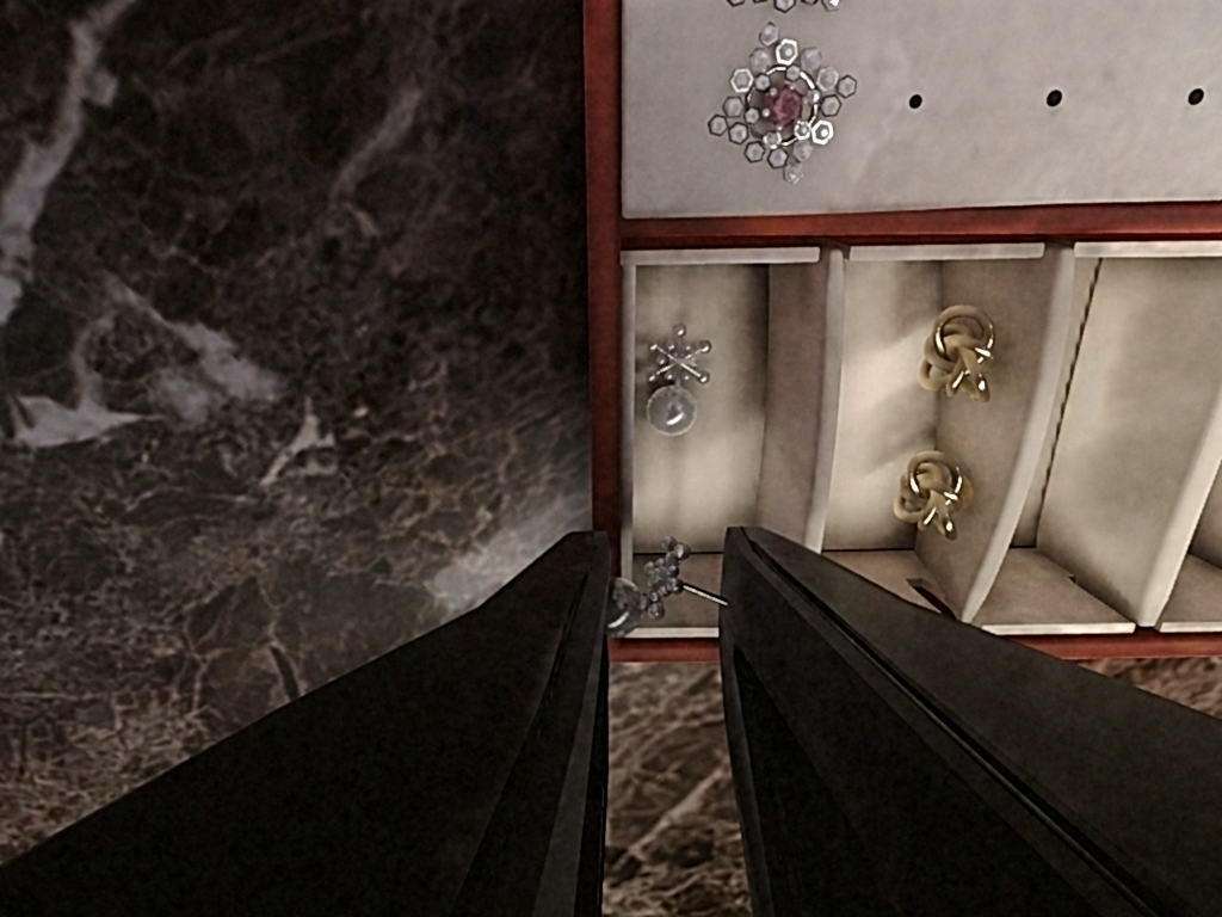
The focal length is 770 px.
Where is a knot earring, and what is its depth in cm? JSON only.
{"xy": [917, 482], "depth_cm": 10.9}
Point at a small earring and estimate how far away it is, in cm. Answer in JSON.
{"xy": [937, 354], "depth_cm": 10.0}
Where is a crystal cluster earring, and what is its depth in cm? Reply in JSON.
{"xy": [784, 108], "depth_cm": 7.6}
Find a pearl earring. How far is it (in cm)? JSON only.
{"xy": [633, 607], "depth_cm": 9.0}
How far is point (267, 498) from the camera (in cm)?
12.7
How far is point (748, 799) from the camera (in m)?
0.08
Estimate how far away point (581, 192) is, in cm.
10.6
